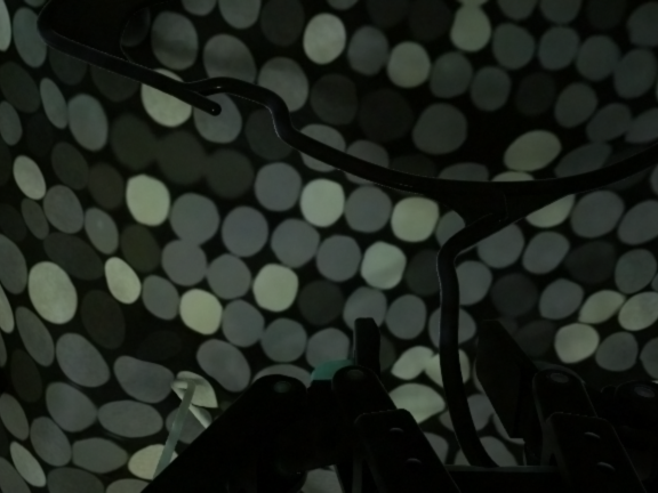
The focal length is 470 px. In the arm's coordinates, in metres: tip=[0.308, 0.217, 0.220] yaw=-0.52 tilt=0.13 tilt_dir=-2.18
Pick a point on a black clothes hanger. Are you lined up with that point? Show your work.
Black clothes hanger: pixel (504, 207)
Going straight down, the gripper lands at: (391, 214)
Error right in the image ≈ 0.032 m
Error up in the image ≈ 0.040 m
Image right, in the arm's axes = (cos(yaw), sin(yaw)) = (cos(-0.52), sin(-0.52)) = (0.868, -0.497)
Image up, in the arm's axes = (-sin(yaw), cos(yaw)) = (0.497, 0.868)
Move = error right · image right + error up · image up = 0.032 · (0.868, -0.497) + 0.040 · (0.497, 0.868) = (0.048, 0.019) m
New position = tip + move = (0.308, 0.217) + (0.048, 0.019) = (0.356, 0.236) m
Length of the move = √(0.048² + 0.019²) = 0.052 m
Lined up (within 0.02 m)? 0.052 ≥ 0.02, so no
